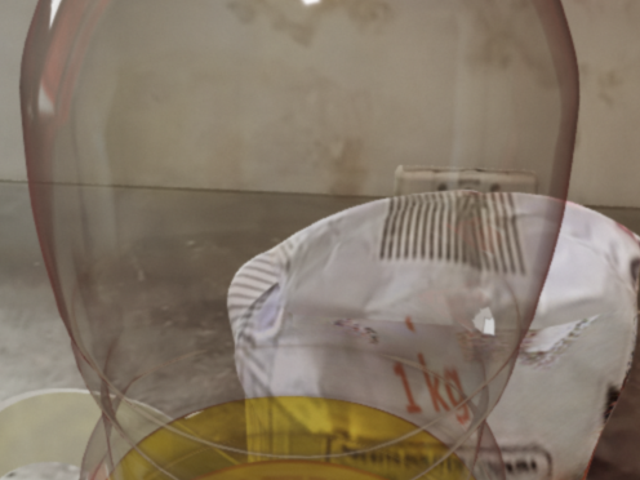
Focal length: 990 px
Say how much deeper pixel (629, 207) sits than pixel (29, 443). I need it in inches. Leave out the unit. 15.5
distance from camera to pixel (632, 341) (inches)? Leave out the unit. 11.6
depth of pixel (622, 321)
I need it in inches. Leave out the unit. 11.4
what depth is pixel (635, 301) at
I need it in inches. Leave out the unit. 11.5
Based on this photo, what's the distance between pixel (595, 426) and pixel (622, 321) (inches)? Leave out the unit. 1.6
What's the z-distance of pixel (595, 426) from the camera (inches)? Leave out the unit. 12.3
